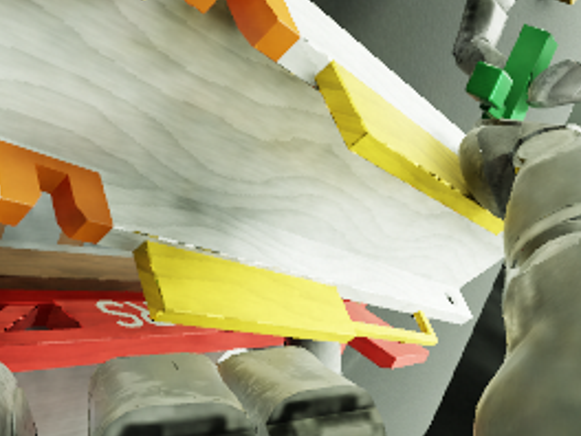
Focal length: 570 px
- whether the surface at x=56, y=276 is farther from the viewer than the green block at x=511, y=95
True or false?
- False
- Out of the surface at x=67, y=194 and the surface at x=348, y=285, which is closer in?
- The surface at x=67, y=194
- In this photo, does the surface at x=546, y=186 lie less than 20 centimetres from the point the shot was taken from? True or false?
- True
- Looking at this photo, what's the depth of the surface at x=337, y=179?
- 14.9 centimetres
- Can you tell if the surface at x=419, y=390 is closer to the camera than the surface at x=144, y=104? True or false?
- False
